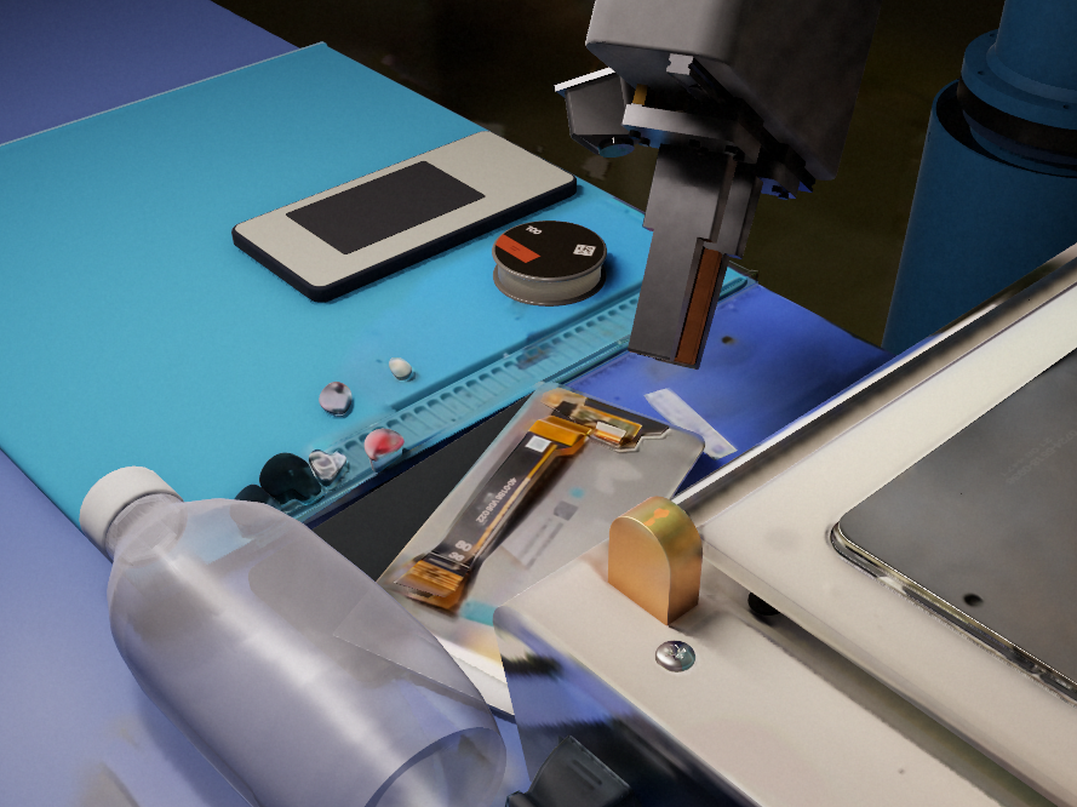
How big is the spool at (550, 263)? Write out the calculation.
True size ≈ 4.5 cm
Endpoints: (496, 263), (603, 263)
Size in the image = 603 − 496 = 107 px
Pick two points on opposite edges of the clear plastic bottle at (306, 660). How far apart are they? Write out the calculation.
True size ≈ 6.6 cm
Endpoints: (206, 762), (380, 587)
Size in the image = √((380 − 206)² + (762 − 587)²) = 247 px
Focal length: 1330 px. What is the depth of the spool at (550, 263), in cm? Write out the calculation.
Distance from the camera = focal length × true size ÷ size in the image = 1330 × 4.5 ÷ 107 = 55.9 cm
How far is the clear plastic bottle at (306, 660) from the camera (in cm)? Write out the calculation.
Distance from the camera = focal length × true size ÷ size in the image = 1330 × 6.6 ÷ 247 = 35.5 cm
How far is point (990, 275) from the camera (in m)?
0.837
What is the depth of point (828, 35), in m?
0.432
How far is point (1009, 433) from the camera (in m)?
0.324
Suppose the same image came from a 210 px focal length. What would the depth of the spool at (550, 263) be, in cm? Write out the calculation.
Distance from the camera = focal length × true size ÷ size in the image = 210 × 4.5 ÷ 107 = 8.8 cm
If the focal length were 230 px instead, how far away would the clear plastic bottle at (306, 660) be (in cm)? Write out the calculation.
Distance from the camera = focal length × true size ÷ size in the image = 230 × 6.6 ÷ 247 = 6.1 cm
